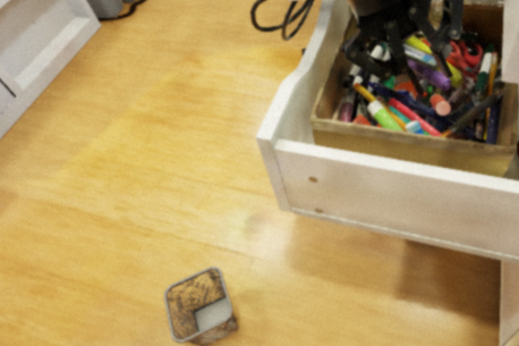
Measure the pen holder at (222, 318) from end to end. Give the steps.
True size ≈ 10.2 cm
Opposite edges: (167, 319), (231, 300)
Size in the image = √((231 − 167)² + (319 − 300)²) = 67 px
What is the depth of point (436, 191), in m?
0.384
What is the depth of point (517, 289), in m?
0.616
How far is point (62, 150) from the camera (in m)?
1.068
